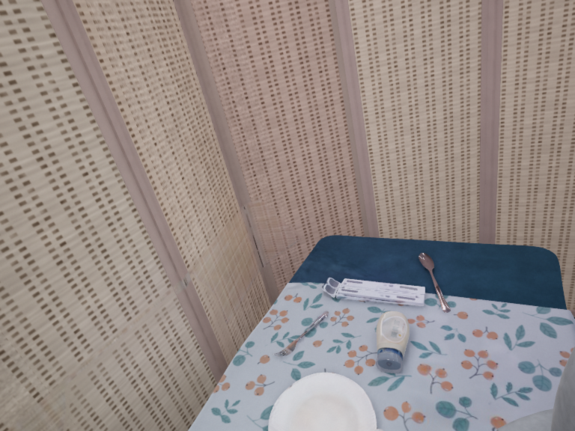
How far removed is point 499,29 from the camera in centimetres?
117.9

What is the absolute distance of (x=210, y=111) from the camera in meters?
1.128

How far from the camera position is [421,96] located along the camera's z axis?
1.282 m

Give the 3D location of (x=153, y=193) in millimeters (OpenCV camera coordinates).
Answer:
(-303, -50, 849)

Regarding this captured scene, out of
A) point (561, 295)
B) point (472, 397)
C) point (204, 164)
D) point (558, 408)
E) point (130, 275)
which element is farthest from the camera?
point (204, 164)

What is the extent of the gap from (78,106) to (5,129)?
0.419ft

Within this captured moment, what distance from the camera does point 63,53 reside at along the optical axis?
665 millimetres

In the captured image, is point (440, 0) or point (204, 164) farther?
point (440, 0)

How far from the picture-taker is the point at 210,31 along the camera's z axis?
106.8cm

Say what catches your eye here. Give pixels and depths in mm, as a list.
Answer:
- metal spoon [427, 262]: 1076 mm
- silver fork [324, 314]: 975 mm
- cream squeeze bottle [391, 333]: 821 mm

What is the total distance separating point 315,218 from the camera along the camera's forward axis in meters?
1.418

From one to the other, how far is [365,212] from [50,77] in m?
1.120

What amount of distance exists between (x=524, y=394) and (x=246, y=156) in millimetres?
949

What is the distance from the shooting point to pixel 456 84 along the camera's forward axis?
126.4cm

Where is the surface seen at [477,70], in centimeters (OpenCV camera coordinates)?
(62.8, -47.9, 124.4)

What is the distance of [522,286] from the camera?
0.920 metres

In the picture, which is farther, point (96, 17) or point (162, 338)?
point (162, 338)

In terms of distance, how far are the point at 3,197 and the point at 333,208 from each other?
1.034 m
